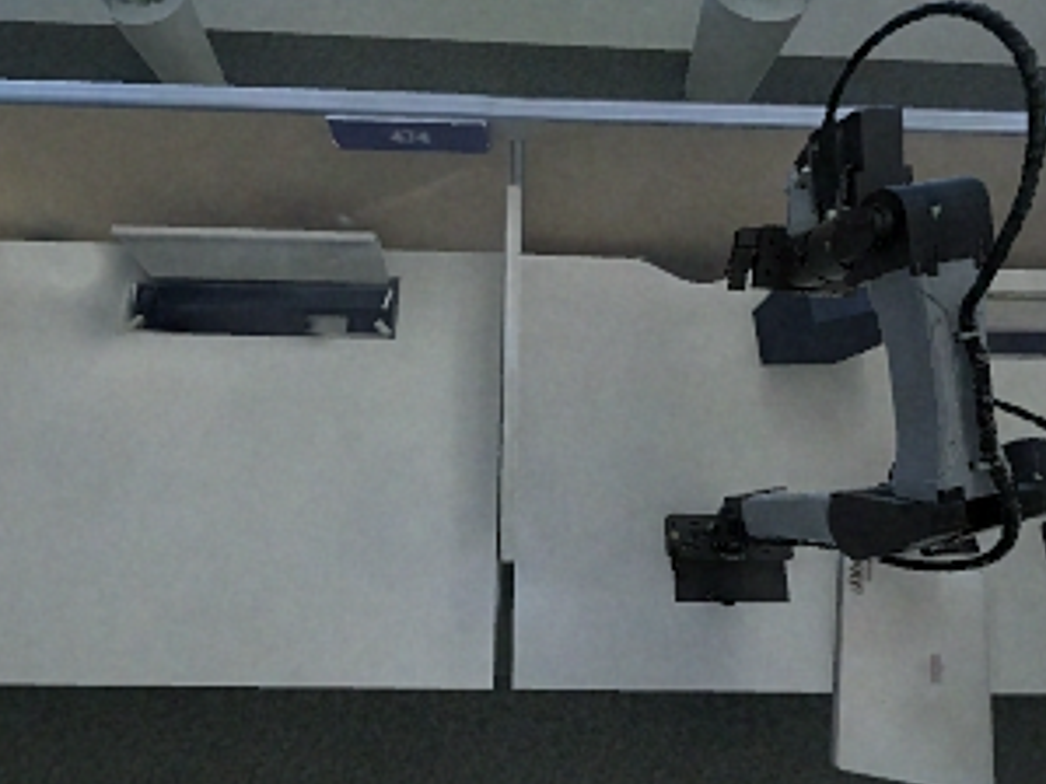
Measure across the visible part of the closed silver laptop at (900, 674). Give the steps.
True size ≈ 23.8 cm
Edges: (832, 672), (989, 678)
Size in the image = √((989 - 832)² + (678 - 672)²) = 157 px
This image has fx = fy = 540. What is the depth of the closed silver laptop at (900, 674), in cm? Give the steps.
Depth = focal length · true size / size in the image = 540 · 23.8 / 157 = 81.9 cm
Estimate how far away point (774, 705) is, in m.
1.498
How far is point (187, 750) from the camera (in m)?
1.435
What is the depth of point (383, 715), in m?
1.468
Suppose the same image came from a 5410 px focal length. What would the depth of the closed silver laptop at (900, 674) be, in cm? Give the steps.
Depth = focal length · true size / size in the image = 5410 · 23.8 / 157 = 820.1 cm
